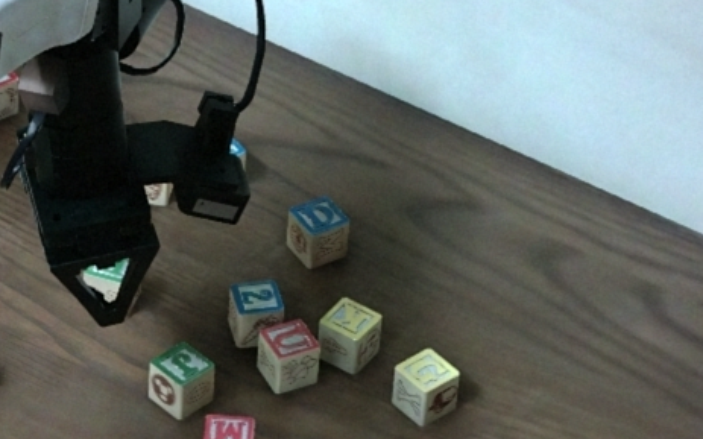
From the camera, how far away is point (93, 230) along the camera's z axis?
2227 millimetres

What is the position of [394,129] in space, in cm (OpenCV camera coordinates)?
(2.9, -6.2, 260.3)

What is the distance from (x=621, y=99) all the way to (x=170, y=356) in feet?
1.202

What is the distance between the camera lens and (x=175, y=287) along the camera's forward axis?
2.464 m

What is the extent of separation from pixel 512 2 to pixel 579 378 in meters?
0.269

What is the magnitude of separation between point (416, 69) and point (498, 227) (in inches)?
5.57

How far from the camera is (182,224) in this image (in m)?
2.513

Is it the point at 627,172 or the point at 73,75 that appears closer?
the point at 73,75

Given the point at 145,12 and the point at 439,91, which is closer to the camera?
the point at 145,12

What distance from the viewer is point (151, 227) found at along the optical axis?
225.9 cm

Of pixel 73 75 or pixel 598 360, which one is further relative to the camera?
pixel 598 360

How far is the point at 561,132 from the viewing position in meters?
2.561

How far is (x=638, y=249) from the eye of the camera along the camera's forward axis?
2.523 m

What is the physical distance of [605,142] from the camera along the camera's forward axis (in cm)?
254.4

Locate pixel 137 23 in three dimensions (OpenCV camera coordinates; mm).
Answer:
(-126, -116, 2226)

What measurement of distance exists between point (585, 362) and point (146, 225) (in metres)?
0.349

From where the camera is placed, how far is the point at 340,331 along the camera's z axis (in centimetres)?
239.6
